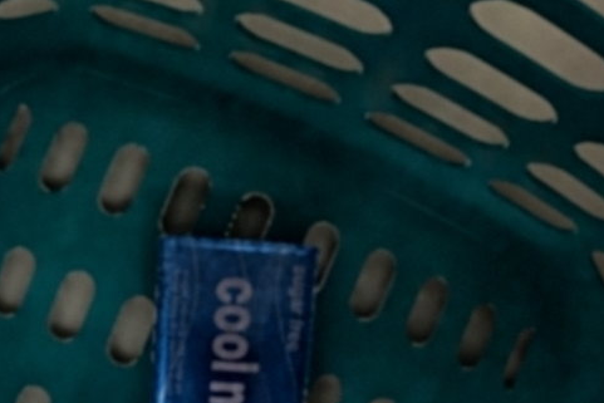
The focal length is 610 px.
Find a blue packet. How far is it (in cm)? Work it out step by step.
Pixel: (202, 319)
Edges: (150, 386), (305, 396)
Size in pixels = √((305 - 150)² + (396 - 386)²) = 155 px
True size ≈ 3.8 cm
Distance from the camera = focal length · true size / size in pixels = 610 · 3.8 / 155 = 15.0 cm
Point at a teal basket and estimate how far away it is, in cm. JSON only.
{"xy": [568, 372], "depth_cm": 15.8}
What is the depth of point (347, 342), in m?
0.164
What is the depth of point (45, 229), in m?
0.160
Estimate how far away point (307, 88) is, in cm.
16.4
